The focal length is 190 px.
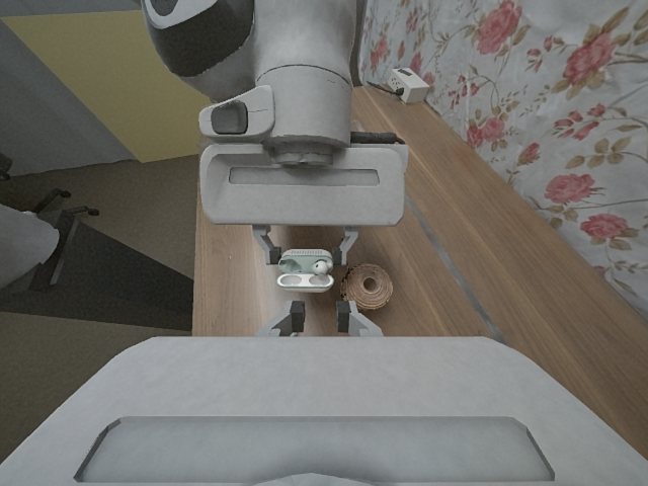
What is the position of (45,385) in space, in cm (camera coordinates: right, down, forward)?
(-140.8, 71.8, 95.4)

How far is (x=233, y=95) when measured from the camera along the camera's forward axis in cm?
19.0

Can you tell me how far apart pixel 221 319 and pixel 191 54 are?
0.325 m

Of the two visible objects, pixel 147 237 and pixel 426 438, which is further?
pixel 147 237

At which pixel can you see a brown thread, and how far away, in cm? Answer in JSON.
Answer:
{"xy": [371, 285], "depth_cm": 28.6}

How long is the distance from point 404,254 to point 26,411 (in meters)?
1.845

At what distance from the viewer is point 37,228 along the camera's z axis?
338 millimetres

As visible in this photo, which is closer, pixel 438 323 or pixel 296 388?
pixel 296 388

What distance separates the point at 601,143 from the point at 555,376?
1.324ft

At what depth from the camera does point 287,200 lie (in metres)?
0.184

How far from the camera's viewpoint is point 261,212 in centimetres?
18.6

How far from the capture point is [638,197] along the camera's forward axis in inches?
12.37

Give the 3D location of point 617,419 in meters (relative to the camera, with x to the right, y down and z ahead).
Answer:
(0.403, 0.243, 0.260)

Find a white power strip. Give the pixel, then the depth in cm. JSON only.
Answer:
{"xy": [408, 85], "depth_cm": 60.9}

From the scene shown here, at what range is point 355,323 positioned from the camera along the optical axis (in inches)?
5.10

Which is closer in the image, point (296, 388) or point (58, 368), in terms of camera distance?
point (296, 388)

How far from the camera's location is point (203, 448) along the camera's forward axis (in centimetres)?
6.1

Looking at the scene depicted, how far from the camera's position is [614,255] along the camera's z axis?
0.352m

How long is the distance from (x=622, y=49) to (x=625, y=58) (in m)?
0.015
